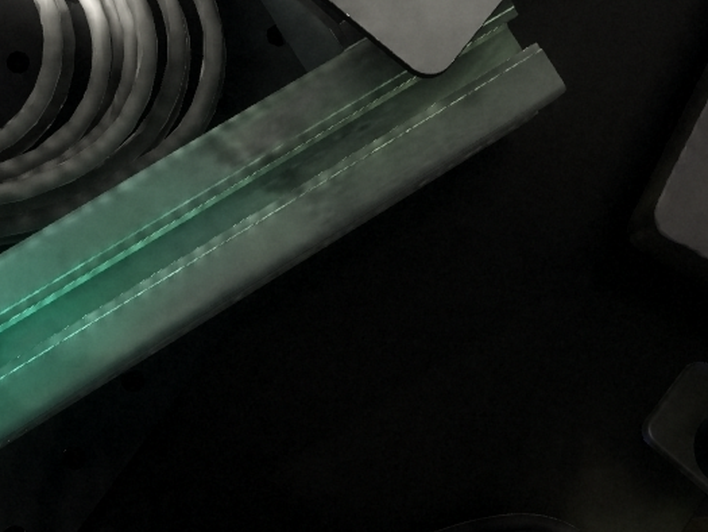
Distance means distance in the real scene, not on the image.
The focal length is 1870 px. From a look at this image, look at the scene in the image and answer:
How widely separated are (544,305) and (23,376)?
0.157 meters

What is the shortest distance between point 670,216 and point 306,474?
0.123 m

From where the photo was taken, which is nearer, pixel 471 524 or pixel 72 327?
pixel 72 327

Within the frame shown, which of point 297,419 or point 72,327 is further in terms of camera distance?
point 297,419

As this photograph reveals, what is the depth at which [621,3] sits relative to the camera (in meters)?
0.556

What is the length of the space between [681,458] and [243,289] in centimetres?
14.3

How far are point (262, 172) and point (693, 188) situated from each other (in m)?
0.123

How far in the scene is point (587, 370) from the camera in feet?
1.754

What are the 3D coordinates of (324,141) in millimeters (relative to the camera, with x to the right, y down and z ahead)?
(-8, -33, 493)

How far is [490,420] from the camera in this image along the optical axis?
52.7 cm

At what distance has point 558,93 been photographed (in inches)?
19.53

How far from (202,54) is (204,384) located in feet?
0.298

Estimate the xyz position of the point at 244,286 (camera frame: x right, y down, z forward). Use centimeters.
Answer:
(-2.7, 0.5, 47.1)

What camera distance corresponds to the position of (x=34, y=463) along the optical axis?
19.31 inches

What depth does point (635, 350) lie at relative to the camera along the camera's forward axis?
53.9 centimetres

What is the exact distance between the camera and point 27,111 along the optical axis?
1.615 feet

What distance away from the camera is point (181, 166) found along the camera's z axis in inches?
18.57

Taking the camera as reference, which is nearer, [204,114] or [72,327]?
[72,327]

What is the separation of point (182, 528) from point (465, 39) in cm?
15.1

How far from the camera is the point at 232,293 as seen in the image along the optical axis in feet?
1.542

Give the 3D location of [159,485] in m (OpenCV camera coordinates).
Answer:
(-0.052, 0.059, 0.506)
